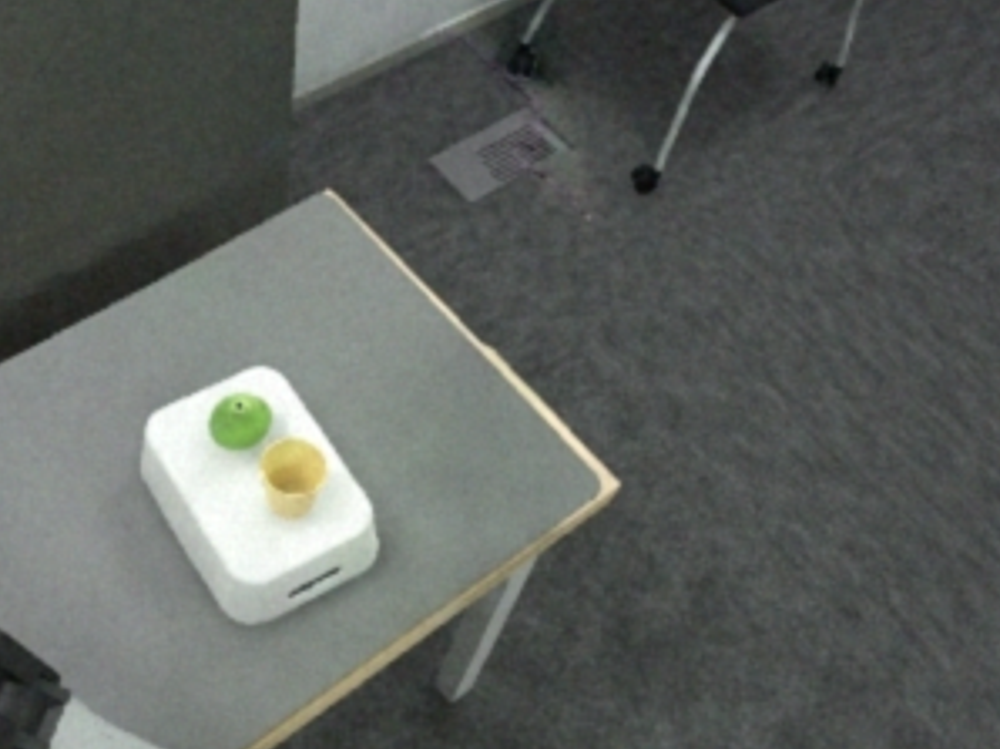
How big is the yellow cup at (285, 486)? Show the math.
Actual size: about 8.9 cm
Opposite edges: (274, 513), (305, 440)
Size in pixels = sqrt((305 - 274)^2 + (513 - 440)^2) = 79 px
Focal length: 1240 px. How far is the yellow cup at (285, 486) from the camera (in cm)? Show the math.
Depth = focal length * actual size / size in pixels = 1240 * 8.9 / 79 = 139.7 cm
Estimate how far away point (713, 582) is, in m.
2.485
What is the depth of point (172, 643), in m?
1.436
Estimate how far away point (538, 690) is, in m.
2.318
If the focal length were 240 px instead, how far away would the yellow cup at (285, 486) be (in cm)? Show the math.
Depth = focal length * actual size / size in pixels = 240 * 8.9 / 79 = 27.0 cm
